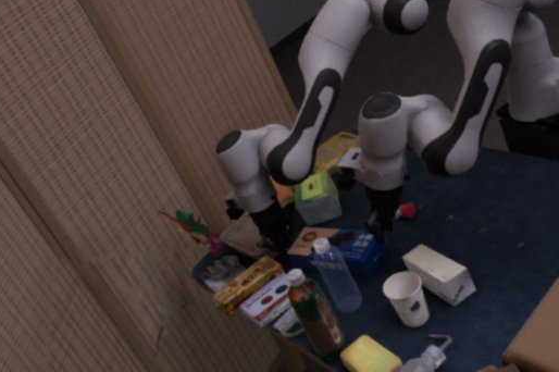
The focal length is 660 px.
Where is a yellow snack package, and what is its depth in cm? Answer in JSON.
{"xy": [253, 275], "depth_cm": 155.8}
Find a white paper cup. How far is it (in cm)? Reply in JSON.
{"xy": [408, 306], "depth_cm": 124.6}
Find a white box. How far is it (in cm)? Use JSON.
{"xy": [456, 284], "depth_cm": 126.1}
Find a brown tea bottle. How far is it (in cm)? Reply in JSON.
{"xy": [332, 344], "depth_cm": 127.7}
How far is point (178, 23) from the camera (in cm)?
199.4
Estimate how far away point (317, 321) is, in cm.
125.0
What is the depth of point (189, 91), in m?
2.038
